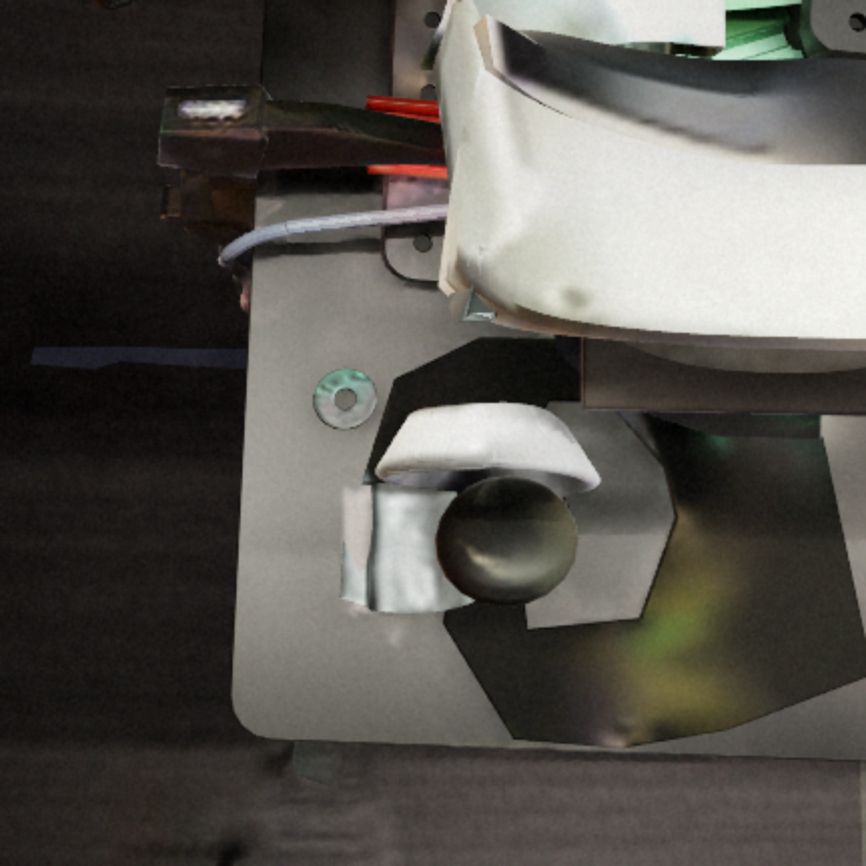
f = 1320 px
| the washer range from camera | 17.2 inches. |
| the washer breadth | 0.8 inches. |
